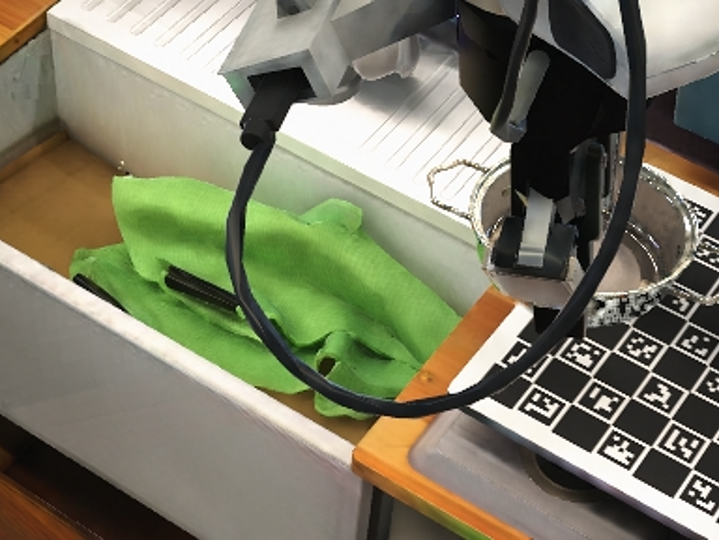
viewer distance to pixel x=0, y=426 = 112.2 cm
farther from viewpoint pixel x=122, y=516 vs pixel x=410, y=360 = Pixel x=122, y=516
true distance pixel x=21, y=359 to pixel x=58, y=389 = 2.7 cm
pixel x=161, y=368 depth estimate = 82.1 cm
